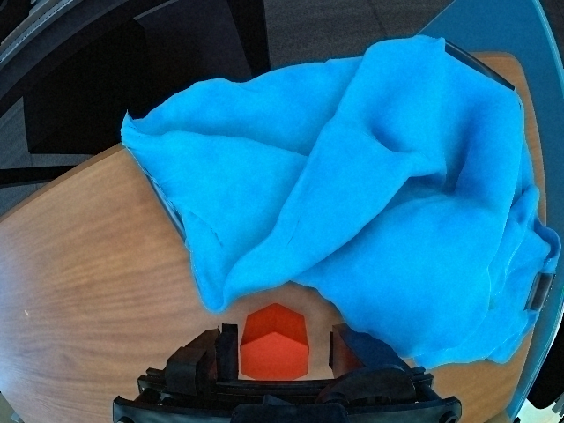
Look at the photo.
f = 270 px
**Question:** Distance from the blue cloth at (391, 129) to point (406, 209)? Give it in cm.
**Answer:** approx. 3 centimeters

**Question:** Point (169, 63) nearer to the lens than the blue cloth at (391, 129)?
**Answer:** no

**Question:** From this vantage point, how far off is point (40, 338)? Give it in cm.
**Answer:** approx. 14 centimeters

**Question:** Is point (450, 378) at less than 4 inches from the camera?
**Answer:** no

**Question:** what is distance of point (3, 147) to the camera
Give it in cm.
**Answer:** approx. 77 centimeters

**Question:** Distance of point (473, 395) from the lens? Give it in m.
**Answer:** approx. 0.15 meters

